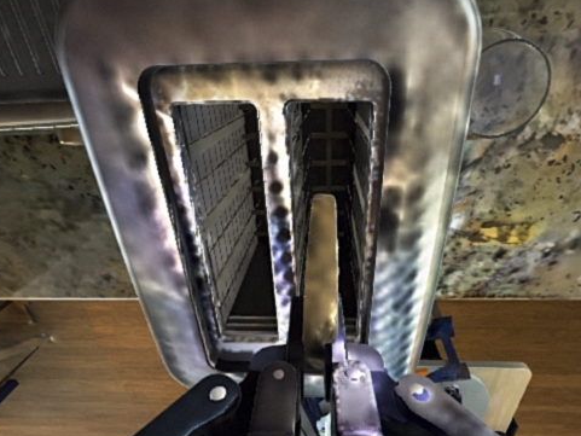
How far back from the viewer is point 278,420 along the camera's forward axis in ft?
0.26

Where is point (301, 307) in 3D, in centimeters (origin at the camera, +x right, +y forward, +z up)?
(0.5, 12.6, -3.7)

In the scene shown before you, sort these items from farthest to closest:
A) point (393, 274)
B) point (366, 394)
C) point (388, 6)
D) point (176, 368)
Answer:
point (176, 368) → point (393, 274) → point (388, 6) → point (366, 394)

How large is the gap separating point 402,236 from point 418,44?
0.282 feet

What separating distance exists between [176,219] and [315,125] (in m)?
0.18

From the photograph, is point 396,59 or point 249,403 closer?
point 249,403

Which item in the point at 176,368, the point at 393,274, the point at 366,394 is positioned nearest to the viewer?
the point at 366,394

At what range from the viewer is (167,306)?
0.20 m

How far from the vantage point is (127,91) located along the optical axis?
0.15 meters

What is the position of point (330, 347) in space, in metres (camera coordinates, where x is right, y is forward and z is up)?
(0.014, 0.104, -0.044)

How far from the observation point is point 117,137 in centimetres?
15.6

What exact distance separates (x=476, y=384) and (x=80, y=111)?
73.7 cm

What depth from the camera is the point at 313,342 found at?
0.11 metres

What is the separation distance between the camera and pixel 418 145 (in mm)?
141

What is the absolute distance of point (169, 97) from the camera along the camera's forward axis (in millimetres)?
156

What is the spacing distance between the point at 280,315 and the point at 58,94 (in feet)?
0.78

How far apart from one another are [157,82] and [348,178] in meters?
0.21

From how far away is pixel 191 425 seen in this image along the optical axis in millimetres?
82

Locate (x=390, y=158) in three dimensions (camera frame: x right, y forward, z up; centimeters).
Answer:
(4.7, 14.5, 2.7)

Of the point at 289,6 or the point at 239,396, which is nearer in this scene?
the point at 239,396

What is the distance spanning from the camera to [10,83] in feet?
0.87

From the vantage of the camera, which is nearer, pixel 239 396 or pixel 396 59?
pixel 239 396
